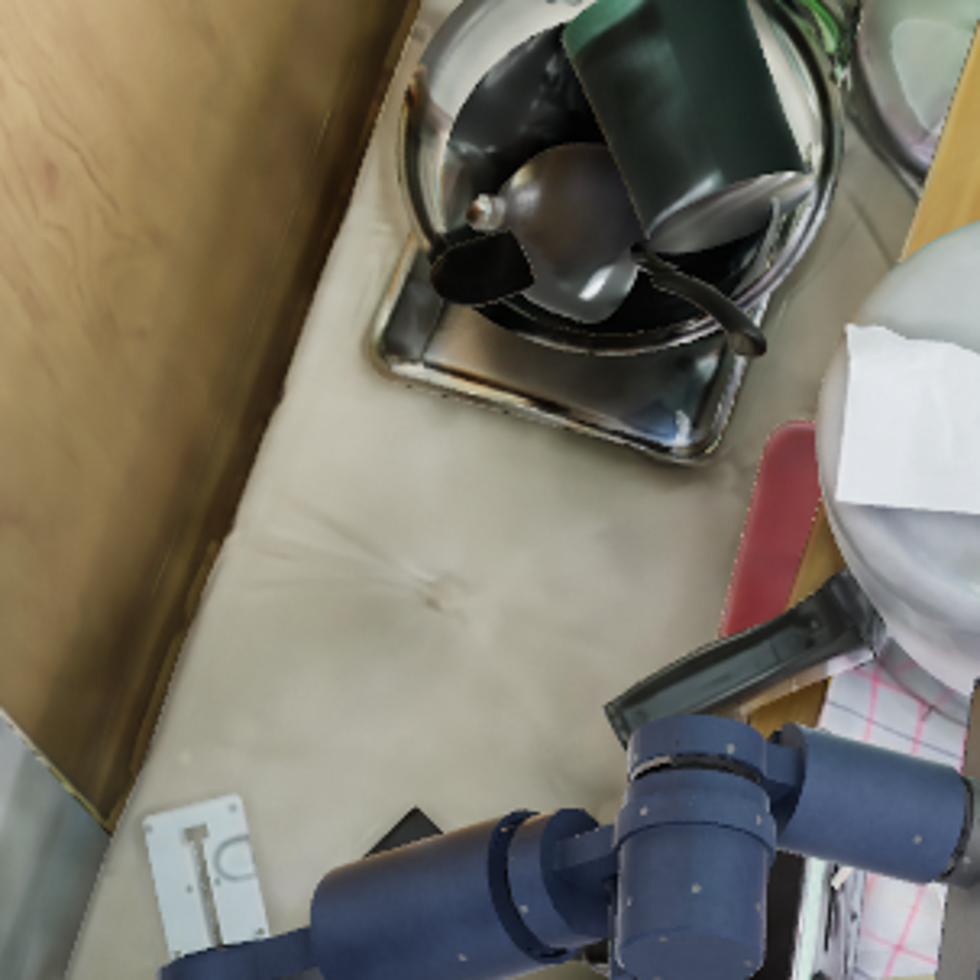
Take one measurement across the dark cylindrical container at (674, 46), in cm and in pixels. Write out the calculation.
Real size ≈ 9.8 cm
Edge pixels: (605, 140), (772, 77)
Size in the image = sqrt((772 - 605)^2 + (140 - 77)^2) = 178 px
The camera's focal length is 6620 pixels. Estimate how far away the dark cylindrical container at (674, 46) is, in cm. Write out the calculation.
Distance = focal length * real size / size in the image = 6620 * 9.8 / 178 = 364.5 cm
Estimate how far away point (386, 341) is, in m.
3.690
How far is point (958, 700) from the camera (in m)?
3.345
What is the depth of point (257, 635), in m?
3.690
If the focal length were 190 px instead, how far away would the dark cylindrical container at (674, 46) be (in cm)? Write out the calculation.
Distance = focal length * real size / size in the image = 190 * 9.8 / 178 = 10.5 cm
